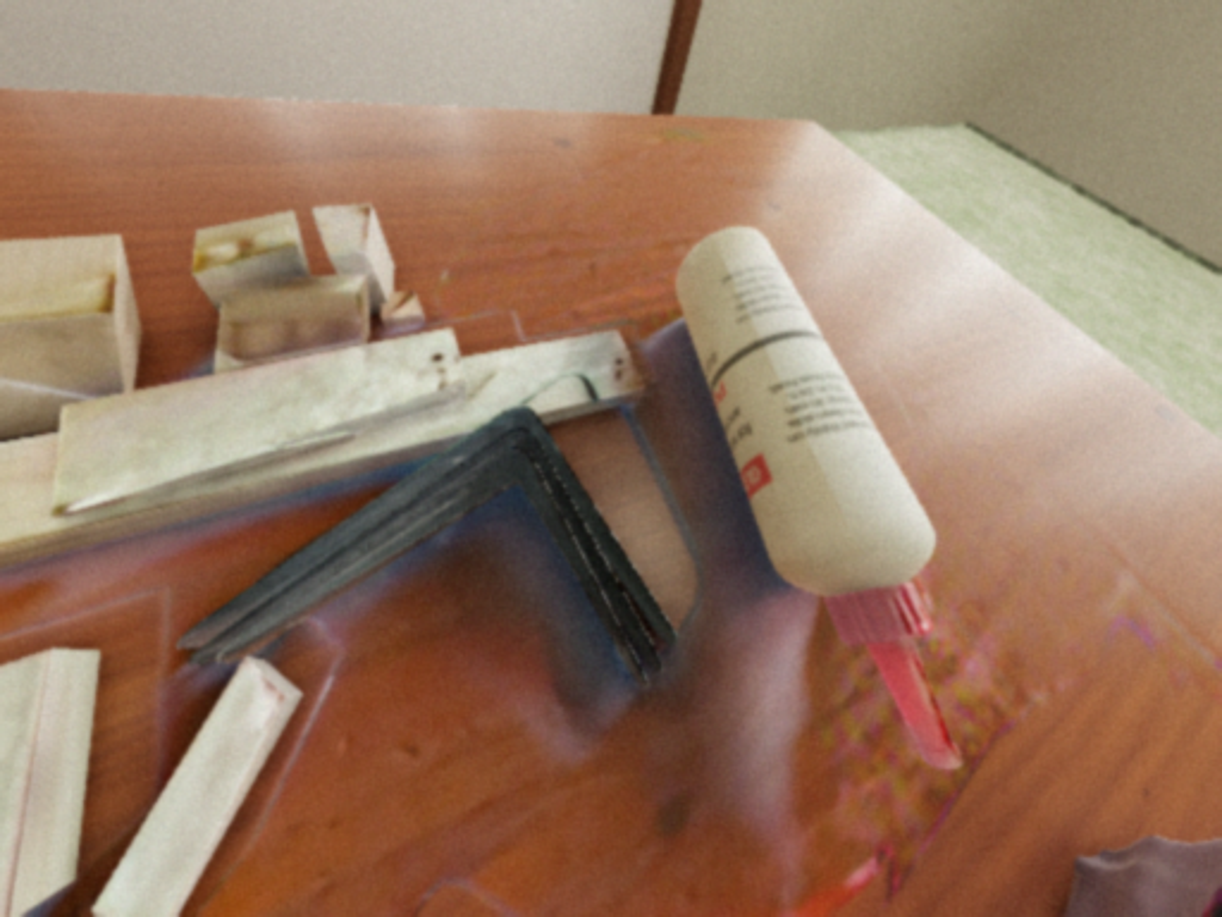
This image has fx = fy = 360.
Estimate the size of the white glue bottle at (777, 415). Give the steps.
Physical size ≈ 18.1 cm
Edge pixels: (686, 258), (876, 586)
Size in pixels = √((876 - 686)² + (586 - 258)²) = 379 px
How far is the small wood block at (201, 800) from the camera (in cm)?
9.5
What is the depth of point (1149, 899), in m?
0.111
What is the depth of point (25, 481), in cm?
12.1
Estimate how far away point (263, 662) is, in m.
0.118
